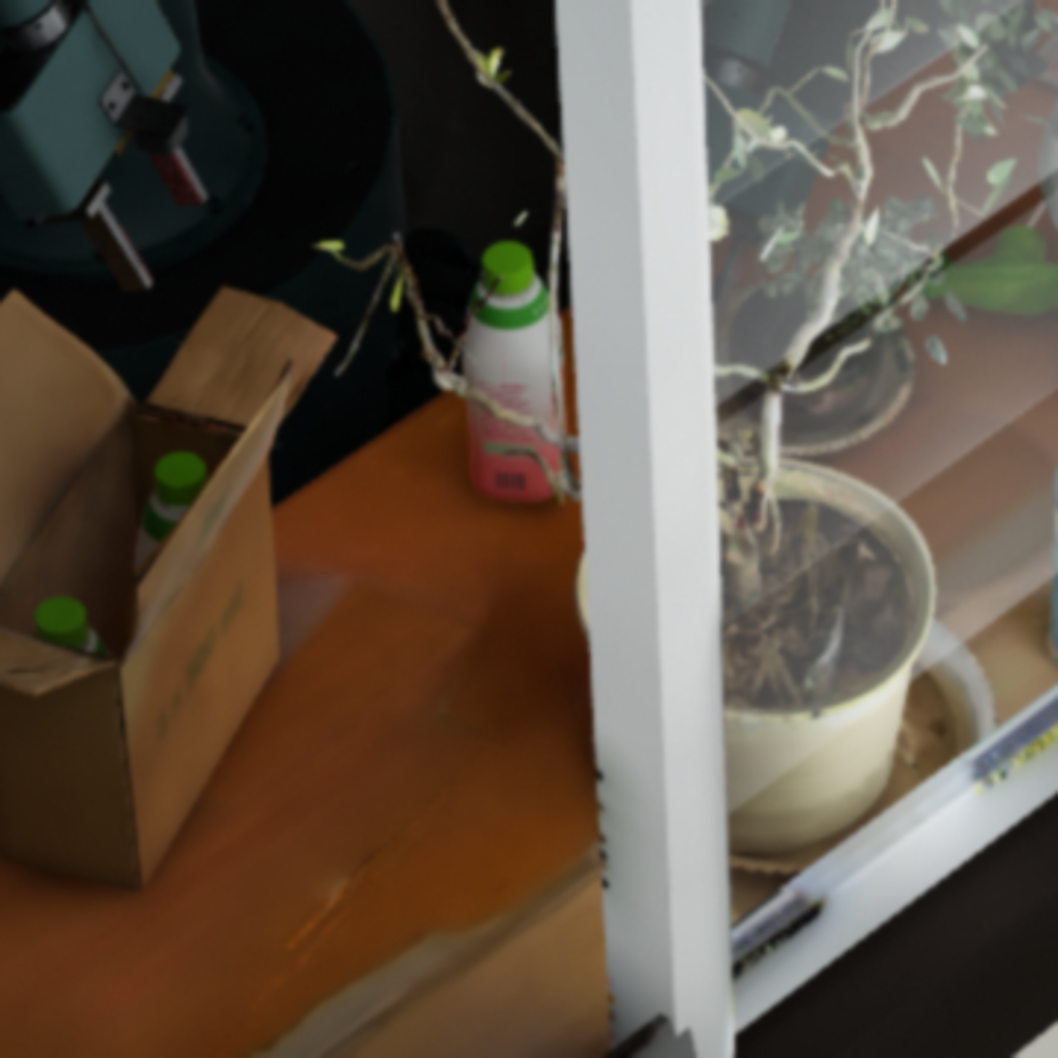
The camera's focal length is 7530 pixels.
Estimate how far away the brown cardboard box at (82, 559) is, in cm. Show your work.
Real size: about 29.9 cm
Edge pixels: (26, 866), (117, 373)
Apparent size = sqrt((117 - 26)^2 + (866 - 373)^2) = 501 px
Distance from the camera = focal length * real size / apparent size = 7530 * 29.9 / 501 = 449.4 cm
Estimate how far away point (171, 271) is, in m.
5.13
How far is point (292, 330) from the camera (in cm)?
453.8
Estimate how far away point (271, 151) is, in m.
5.22
